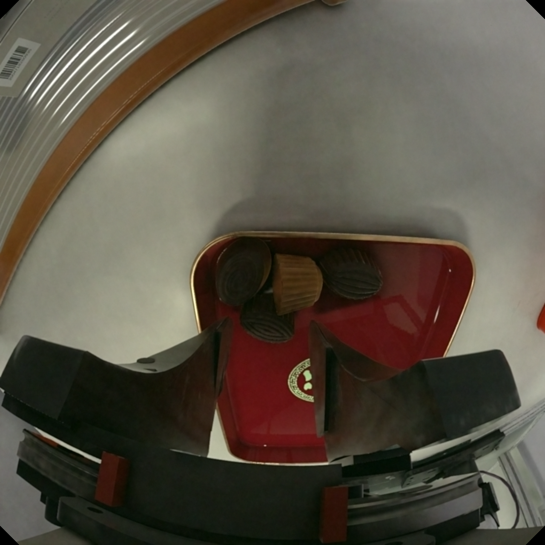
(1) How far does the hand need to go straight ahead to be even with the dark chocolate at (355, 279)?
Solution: 7 millimeters.
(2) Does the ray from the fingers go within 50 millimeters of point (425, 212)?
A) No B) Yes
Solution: A
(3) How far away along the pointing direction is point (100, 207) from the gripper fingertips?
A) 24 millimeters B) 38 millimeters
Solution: B
